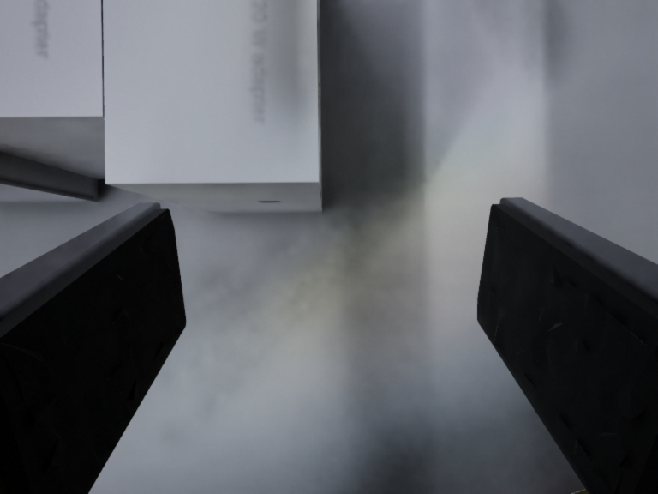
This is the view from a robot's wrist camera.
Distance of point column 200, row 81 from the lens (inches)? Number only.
3.4
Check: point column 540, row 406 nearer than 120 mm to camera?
Yes
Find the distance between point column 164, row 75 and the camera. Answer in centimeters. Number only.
8.7
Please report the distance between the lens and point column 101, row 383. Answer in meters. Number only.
0.052
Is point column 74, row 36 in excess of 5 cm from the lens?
Yes
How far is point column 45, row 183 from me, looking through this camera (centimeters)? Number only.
13.6
